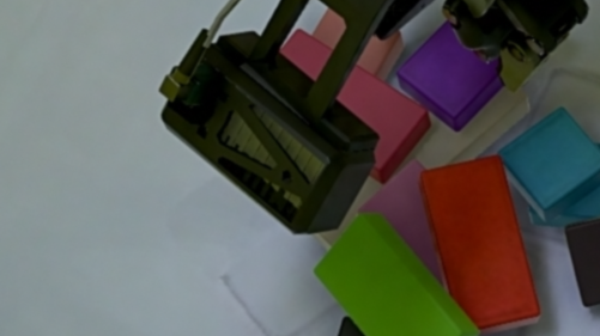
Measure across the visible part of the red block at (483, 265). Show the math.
True span ~ 6.1 cm
Edges: (458, 162), (500, 331)
Span in pixels = sqrt((500 - 458)**2 + (331 - 162)**2) = 174 px
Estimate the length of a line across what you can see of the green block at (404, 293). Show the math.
True span ~ 3.1 cm
Edges: (361, 330), (430, 272)
Span in pixels = sqrt((430 - 361)**2 + (330 - 272)**2) = 90 px
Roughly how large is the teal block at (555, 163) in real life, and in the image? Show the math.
True span ~ 3.1 cm
Edges: (518, 190), (590, 138)
Span in pixels = sqrt((590 - 518)**2 + (190 - 138)**2) = 89 px
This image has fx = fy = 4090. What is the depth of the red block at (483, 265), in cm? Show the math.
Distance from the camera = focal length * true span / span in pixels = 4090 * 6.1 / 174 = 143.4 cm
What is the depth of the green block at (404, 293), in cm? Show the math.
Distance from the camera = focal length * true span / span in pixels = 4090 * 3.1 / 90 = 140.9 cm
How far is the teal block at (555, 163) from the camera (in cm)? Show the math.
Distance from the camera = focal length * true span / span in pixels = 4090 * 3.1 / 89 = 142.5 cm
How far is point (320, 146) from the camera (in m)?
1.314
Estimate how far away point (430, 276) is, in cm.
141.6
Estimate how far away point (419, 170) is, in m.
1.441
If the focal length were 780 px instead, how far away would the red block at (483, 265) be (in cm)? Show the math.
Distance from the camera = focal length * true span / span in pixels = 780 * 6.1 / 174 = 27.3 cm
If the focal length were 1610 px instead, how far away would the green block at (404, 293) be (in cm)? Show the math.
Distance from the camera = focal length * true span / span in pixels = 1610 * 3.1 / 90 = 55.5 cm
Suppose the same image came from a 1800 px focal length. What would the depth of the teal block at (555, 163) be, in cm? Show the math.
Distance from the camera = focal length * true span / span in pixels = 1800 * 3.1 / 89 = 62.7 cm
